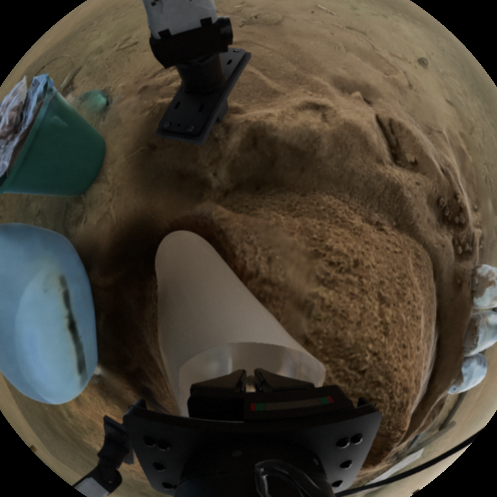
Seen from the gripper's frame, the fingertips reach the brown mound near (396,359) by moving 7.0 inches to the right, 1.0 inches down and 1.4 inches forward.
